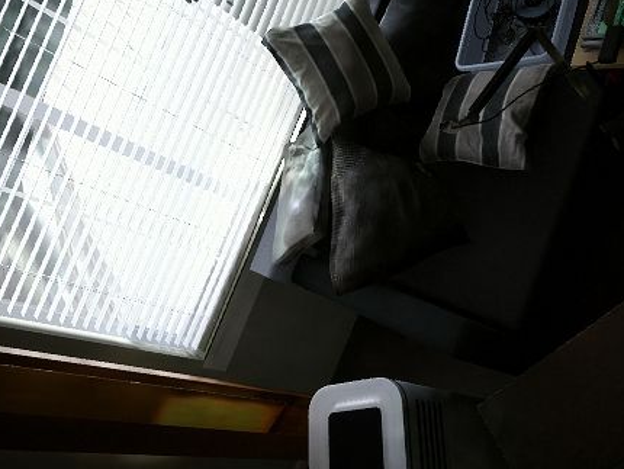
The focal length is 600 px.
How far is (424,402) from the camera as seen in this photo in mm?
1863

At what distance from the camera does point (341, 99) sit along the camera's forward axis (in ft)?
6.893

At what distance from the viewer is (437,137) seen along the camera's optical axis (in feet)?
7.013

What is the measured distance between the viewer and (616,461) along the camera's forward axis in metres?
1.691

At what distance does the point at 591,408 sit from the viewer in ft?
5.820

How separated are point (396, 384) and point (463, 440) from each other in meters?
0.367

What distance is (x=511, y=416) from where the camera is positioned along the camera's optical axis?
6.333ft

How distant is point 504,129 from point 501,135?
0.023 metres

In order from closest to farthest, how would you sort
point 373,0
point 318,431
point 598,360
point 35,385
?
point 35,385
point 598,360
point 318,431
point 373,0

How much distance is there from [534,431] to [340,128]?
122.9 cm

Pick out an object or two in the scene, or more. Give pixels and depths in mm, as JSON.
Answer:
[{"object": "striped pillow", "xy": [324, 52], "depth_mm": 2080}, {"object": "dark pillow", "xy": [367, 185], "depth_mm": 2072}]

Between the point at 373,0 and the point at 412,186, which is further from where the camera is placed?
the point at 373,0

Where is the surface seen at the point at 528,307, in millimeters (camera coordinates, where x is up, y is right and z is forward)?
(-238, 714, 1955)

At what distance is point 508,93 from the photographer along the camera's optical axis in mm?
2033

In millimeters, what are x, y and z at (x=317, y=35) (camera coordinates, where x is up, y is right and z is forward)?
(694, 18, 2082)

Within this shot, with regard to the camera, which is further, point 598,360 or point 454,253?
point 454,253

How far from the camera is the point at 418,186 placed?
2.109 meters

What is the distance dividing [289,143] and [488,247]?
87.8 cm
